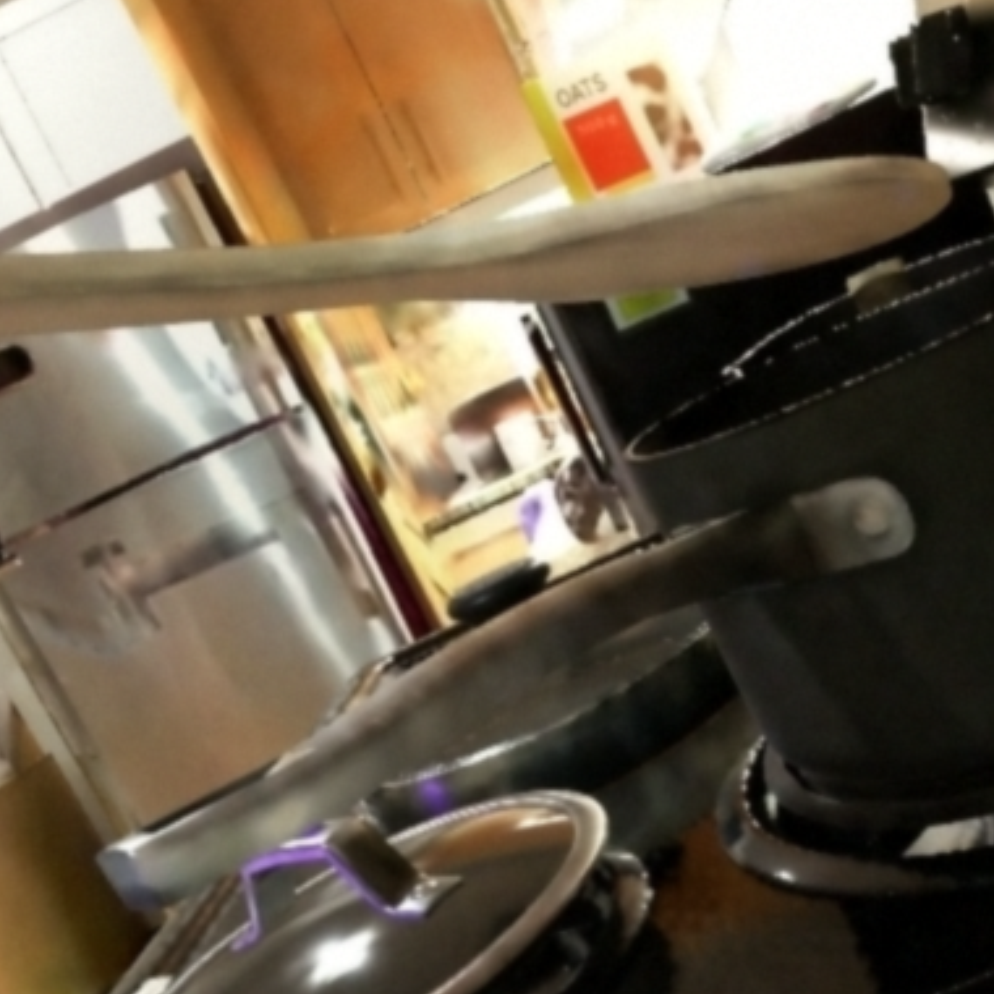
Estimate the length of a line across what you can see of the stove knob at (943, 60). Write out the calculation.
Real size: about 5.0 cm
Opposite edges: (937, 10), (947, 93)
Size in pixels = sqrt((947 - 937)^2 + (93 - 10)^2) = 84 px
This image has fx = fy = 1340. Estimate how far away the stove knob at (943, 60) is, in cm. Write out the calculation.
Distance = focal length * real size / size in pixels = 1340 * 5.0 / 84 = 79.8 cm
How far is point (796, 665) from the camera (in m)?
0.38
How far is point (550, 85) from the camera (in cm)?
127.9
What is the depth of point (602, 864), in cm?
45.3
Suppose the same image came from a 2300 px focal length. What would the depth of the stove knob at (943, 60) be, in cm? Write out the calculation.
Distance = focal length * real size / size in pixels = 2300 * 5.0 / 84 = 136.9 cm
